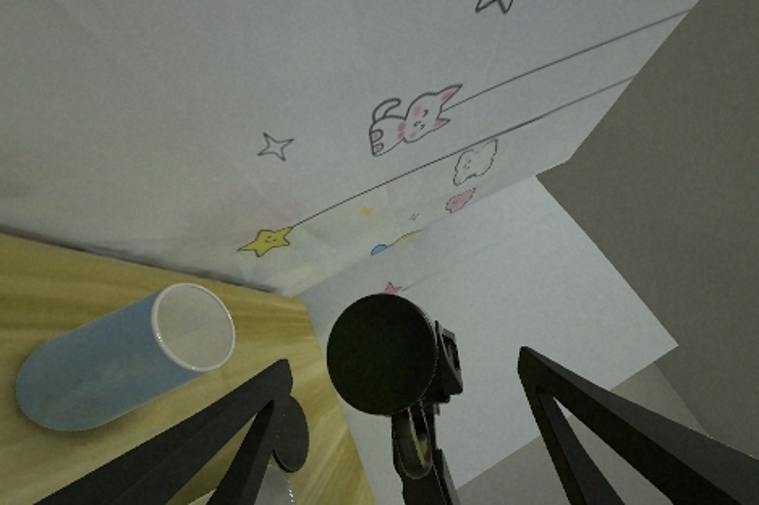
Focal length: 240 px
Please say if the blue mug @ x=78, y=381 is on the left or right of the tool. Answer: Left
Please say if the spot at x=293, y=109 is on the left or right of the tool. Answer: Left
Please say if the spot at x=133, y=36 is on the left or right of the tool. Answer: Left
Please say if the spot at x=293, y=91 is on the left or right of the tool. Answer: Left
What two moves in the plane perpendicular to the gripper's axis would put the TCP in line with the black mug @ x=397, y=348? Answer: 0.005 m left, 0.041 m down
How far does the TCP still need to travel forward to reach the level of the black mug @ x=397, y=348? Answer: 0.053 m
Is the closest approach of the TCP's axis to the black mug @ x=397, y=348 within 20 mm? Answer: No
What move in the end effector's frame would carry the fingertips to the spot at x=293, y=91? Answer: 0.096 m left, 0.142 m up, 0.169 m forward
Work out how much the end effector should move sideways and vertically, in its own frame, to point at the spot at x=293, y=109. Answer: 0.102 m left, 0.130 m up
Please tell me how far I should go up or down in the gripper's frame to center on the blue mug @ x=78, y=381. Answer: 0.056 m down
